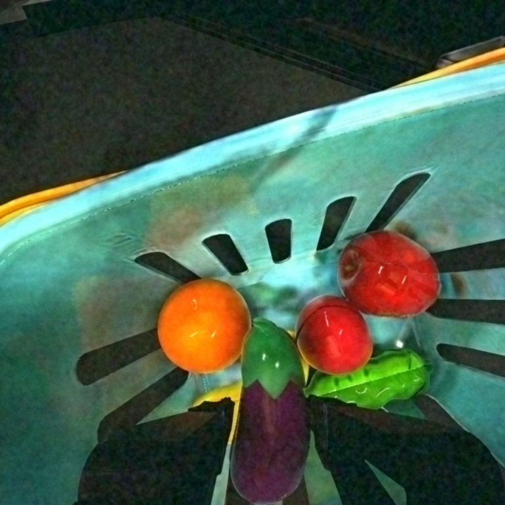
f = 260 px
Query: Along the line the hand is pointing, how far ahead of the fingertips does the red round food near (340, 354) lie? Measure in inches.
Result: Something like 0.7 in.
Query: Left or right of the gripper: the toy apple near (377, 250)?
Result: It's right for the toy apple near (377, 250).
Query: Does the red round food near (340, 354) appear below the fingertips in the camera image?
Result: No.
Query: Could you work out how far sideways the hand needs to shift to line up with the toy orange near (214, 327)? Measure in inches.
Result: Something like 1.2 in to the left.
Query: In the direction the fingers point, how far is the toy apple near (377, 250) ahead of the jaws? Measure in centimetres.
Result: Something like 1.9 cm.
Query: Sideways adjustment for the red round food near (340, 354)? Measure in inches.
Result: Something like 1.6 in to the right.
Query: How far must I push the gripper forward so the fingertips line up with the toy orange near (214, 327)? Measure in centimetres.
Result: Approx. 1.5 cm.
